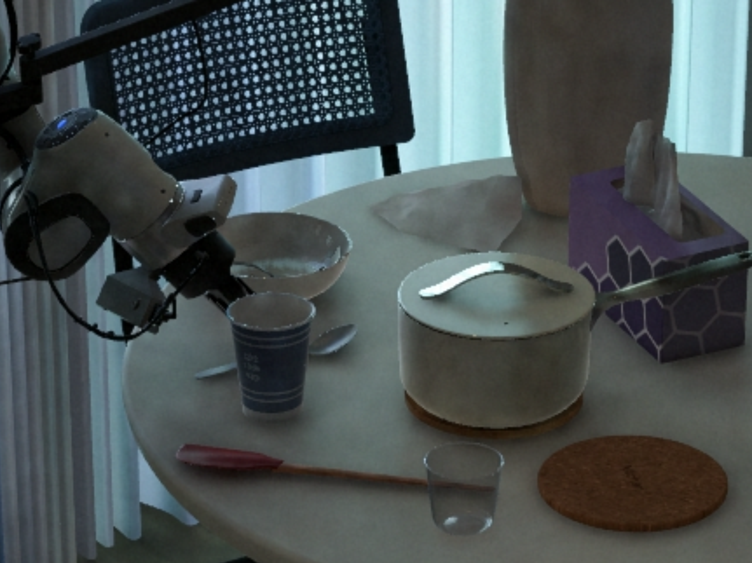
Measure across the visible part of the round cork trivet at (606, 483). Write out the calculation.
Real size ≈ 18.9 cm
Opposite edges: (537, 483), (727, 483)
Apparent size = 727 − 537 = 190 px
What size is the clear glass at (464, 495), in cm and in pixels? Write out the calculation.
Real size ≈ 9.6 cm
Opposite edges: (464, 442), (464, 536)
Apparent size = 536 − 442 = 94 px
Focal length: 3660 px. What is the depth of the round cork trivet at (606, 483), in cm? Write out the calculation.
Depth = focal length × real size / apparent size = 3660 × 18.9 / 190 = 364.1 cm
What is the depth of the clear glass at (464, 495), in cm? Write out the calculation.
Depth = focal length × real size / apparent size = 3660 × 9.6 / 94 = 373.8 cm
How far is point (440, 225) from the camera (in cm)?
418.9
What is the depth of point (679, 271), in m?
3.819
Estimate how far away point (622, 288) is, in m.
3.955
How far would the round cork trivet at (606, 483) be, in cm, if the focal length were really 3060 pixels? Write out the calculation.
Depth = focal length × real size / apparent size = 3060 × 18.9 / 190 = 304.4 cm
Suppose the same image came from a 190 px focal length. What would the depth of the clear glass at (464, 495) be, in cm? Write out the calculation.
Depth = focal length × real size / apparent size = 190 × 9.6 / 94 = 19.4 cm
